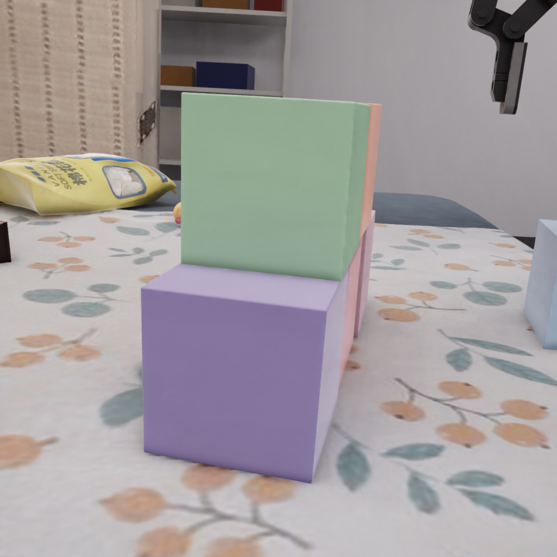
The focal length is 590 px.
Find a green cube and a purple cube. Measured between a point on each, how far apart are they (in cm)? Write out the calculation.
Green cube: at (262, 211), depth ≈ 24.0 cm
Purple cube: at (224, 330), depth ≈ 21.7 cm
Difference in the image plane ≈ 4.8 cm
Depth difference = 24.0 − 21.7 = 2.3 cm
Straight-line distance = √(difference in the image plane² + depth difference²) = √(4.8² + 2.3²) = 5.3 cm
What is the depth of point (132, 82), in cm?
104.8
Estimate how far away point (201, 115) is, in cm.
23.5
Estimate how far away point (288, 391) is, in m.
0.22
